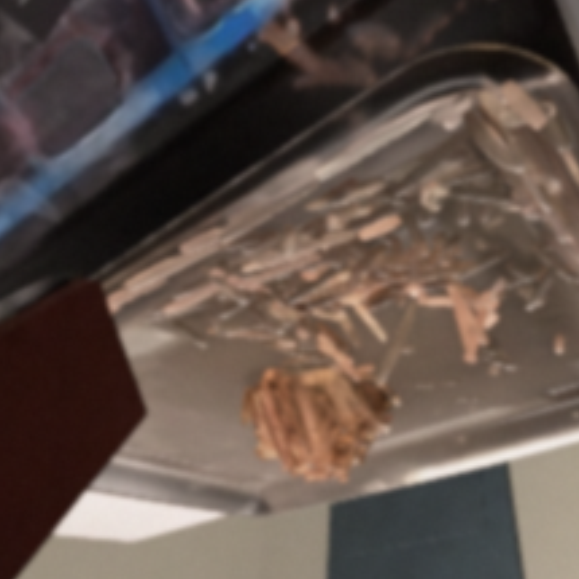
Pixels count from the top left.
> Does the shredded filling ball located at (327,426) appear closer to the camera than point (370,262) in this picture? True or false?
False.
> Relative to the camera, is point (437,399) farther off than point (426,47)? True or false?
True.
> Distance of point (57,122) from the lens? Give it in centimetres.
19.0 centimeters.
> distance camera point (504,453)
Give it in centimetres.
26.9 centimeters.
